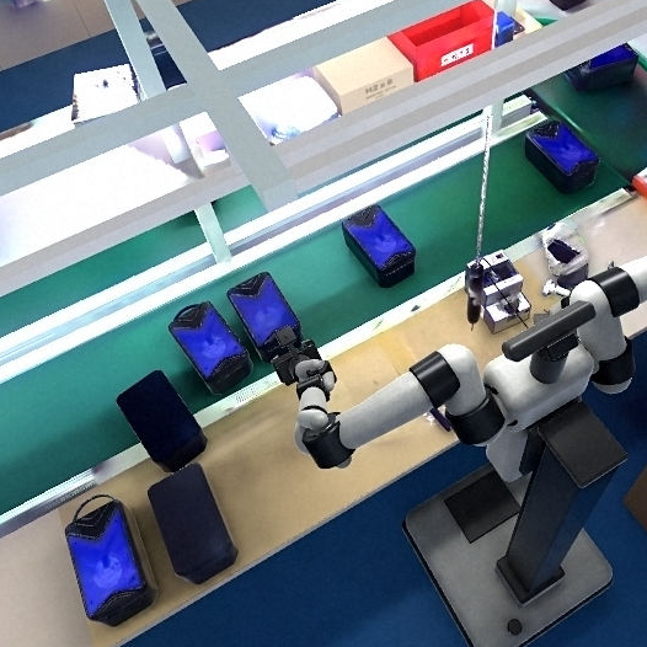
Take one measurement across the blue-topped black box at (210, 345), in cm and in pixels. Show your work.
Physical size ~ 13.9 cm
Endpoints: (189, 361), (232, 331)
Size in the image = sqrt((232 - 189)**2 + (361 - 331)**2) = 52 px
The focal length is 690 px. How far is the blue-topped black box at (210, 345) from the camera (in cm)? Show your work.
Distance from the camera = focal length * physical size / size in the image = 690 * 13.9 / 52 = 184.4 cm
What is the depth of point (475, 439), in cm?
124.8
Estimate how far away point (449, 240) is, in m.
2.18
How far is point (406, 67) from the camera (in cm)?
186.6
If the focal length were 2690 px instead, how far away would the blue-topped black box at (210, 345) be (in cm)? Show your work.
Distance from the camera = focal length * physical size / size in the image = 2690 * 13.9 / 52 = 719.1 cm
